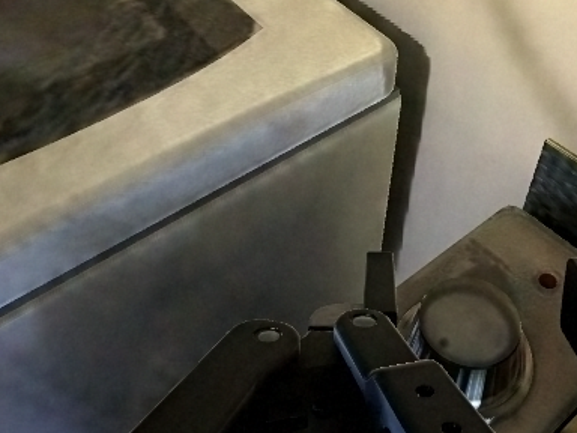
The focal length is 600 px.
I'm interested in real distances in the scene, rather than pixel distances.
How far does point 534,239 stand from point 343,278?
154 millimetres

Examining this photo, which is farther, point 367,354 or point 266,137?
point 266,137

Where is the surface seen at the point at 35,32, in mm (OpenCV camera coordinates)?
(-101, -75, 253)

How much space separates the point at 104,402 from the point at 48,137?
129 millimetres

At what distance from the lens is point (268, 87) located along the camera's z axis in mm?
231

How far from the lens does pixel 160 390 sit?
31.1 cm

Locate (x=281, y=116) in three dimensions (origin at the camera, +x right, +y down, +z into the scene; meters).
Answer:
(-0.002, -0.038, 0.228)

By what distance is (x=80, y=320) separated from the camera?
23.7 cm

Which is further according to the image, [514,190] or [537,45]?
[514,190]

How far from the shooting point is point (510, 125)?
251 mm

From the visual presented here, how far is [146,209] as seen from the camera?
0.218 m

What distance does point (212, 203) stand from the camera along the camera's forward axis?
0.239 metres

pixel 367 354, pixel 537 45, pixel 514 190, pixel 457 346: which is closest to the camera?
pixel 367 354

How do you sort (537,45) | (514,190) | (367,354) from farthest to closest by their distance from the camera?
(514,190) → (537,45) → (367,354)

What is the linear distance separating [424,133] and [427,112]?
0.048 ft

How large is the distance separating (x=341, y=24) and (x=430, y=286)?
0.397 ft

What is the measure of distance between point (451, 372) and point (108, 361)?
0.499 feet

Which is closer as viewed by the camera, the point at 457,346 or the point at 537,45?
the point at 457,346

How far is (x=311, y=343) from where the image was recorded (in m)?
0.126

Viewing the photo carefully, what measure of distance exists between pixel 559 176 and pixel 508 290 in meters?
0.062

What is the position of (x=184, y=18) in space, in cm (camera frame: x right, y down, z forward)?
(-4.4, -8.4, 25.8)

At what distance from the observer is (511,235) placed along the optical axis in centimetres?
22.6

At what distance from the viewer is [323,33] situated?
10.02 inches
